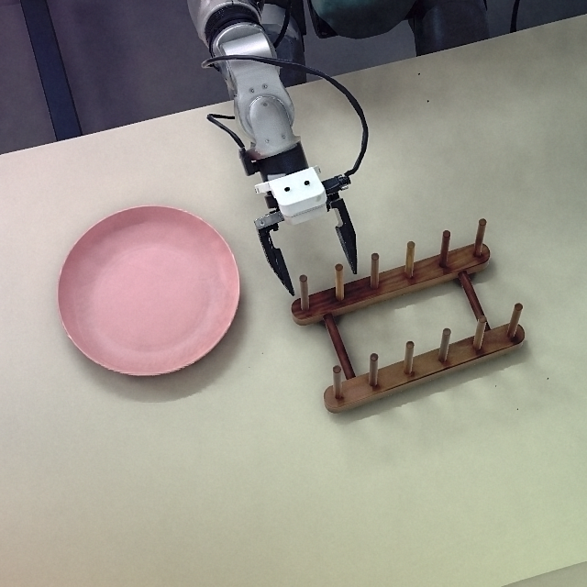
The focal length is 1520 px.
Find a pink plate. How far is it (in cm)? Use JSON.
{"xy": [159, 288], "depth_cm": 159.8}
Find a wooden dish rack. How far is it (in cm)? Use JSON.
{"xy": [377, 380], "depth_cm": 153.6}
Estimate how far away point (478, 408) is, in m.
1.540
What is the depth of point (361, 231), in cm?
161.9
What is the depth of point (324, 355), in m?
1.568
